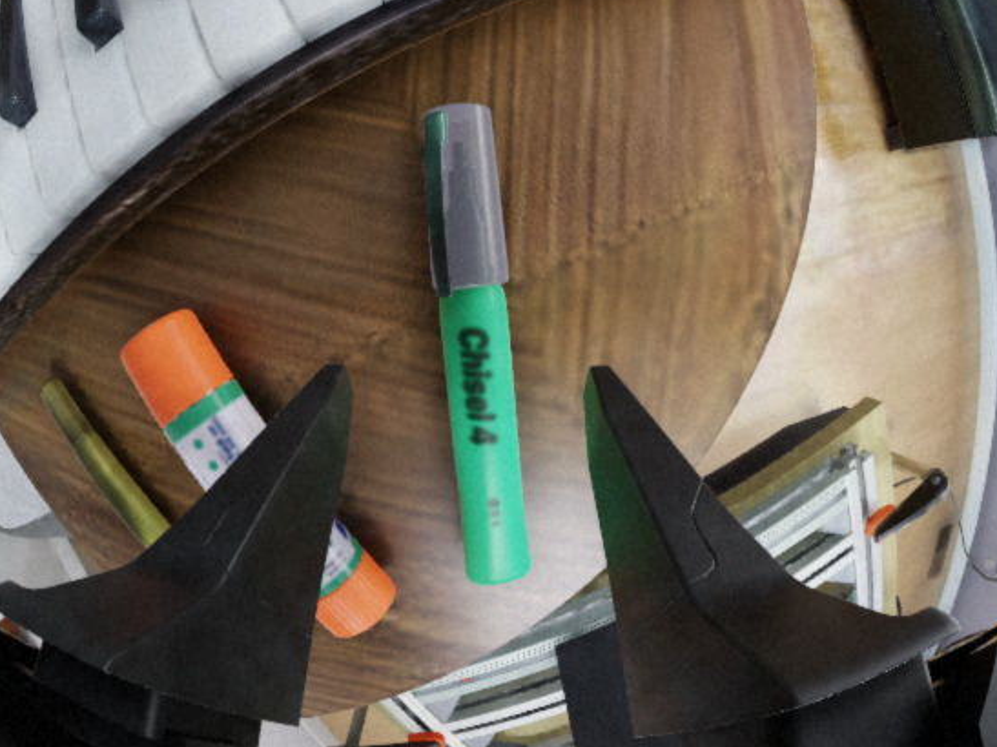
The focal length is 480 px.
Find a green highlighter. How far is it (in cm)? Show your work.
Location: (476, 363)
Opposite edges: (452, 438), (517, 432)
Size in pixels = sqrt((517 - 452)^2 + (438 - 432)^2) = 65 px
Actual size ≈ 1.6 cm
Depth = focal length * actual size / size in pixels = 480 * 1.6 / 65 = 11.8 cm
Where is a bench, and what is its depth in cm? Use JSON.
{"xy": [934, 33], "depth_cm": 70.6}
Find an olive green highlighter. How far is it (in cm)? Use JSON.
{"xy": [143, 527], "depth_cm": 11.9}
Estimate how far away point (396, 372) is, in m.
0.129
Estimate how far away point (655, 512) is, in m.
0.062
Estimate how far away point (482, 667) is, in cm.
33.6
